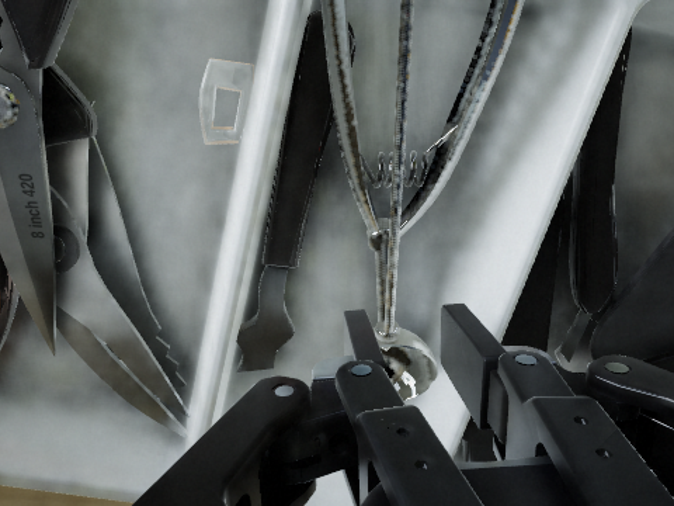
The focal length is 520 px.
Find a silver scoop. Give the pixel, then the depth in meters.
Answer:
(398, 353), 0.243 meters

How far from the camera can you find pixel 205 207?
21.1 centimetres

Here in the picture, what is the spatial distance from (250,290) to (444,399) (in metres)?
0.093

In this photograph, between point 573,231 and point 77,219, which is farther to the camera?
point 573,231

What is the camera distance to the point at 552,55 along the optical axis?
0.186 meters

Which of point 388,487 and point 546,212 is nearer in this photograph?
point 388,487

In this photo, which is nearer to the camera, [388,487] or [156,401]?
[388,487]

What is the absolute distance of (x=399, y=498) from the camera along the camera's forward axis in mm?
79

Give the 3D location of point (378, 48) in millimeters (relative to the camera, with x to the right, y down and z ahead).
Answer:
(15, -77, 197)

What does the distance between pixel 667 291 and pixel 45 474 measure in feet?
0.854

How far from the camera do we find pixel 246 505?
0.323 ft

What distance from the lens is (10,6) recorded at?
0.132 metres

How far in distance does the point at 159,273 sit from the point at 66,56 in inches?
3.58

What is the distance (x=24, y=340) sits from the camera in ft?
0.732

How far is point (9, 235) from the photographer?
169mm

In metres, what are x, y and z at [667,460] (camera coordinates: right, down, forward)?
(0.072, 0.045, 0.120)

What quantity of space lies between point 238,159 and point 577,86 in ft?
0.390

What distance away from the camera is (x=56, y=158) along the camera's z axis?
0.175 metres
